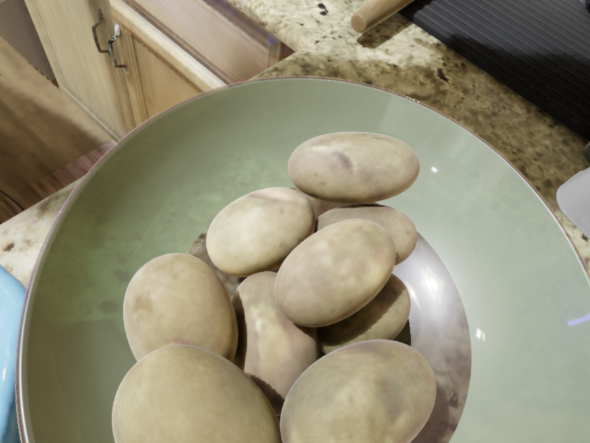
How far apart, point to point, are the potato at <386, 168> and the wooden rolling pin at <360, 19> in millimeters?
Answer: 252
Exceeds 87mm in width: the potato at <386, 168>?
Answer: nope
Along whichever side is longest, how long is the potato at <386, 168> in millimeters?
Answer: 90
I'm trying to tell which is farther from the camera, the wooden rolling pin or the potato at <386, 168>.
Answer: wooden rolling pin
